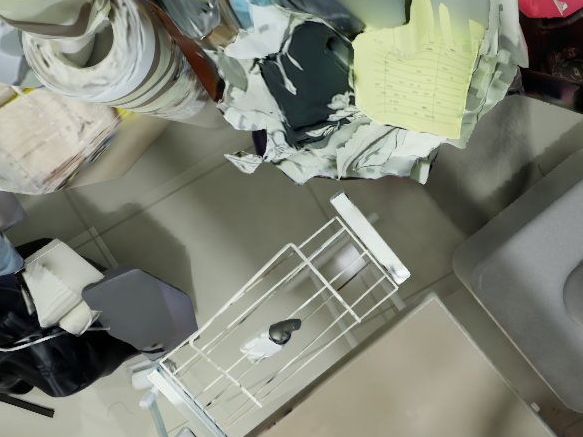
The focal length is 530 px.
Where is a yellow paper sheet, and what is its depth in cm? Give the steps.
Location: (420, 82)
Endpoints: (352, 44), (471, 72)
Size in pixels = sqrt((471 - 352)**2 + (72 - 44)**2) = 122 px
Actual size ~ 15.7 cm
Depth = focal length * actual size / size in pixels = 530 * 15.7 / 122 = 68.2 cm
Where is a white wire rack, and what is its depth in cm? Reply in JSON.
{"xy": [197, 413], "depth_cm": 66.4}
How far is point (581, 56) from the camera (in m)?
0.78
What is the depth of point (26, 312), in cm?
123.8
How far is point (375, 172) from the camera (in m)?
0.79
